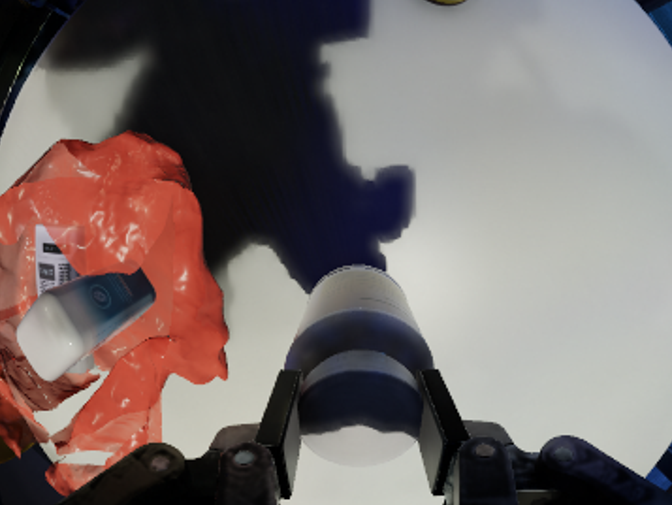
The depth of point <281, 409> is 8 cm.
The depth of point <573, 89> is 19 cm.
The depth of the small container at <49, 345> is 13 cm.
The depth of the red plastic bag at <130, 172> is 18 cm.
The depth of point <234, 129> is 21 cm.
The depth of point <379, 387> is 9 cm.
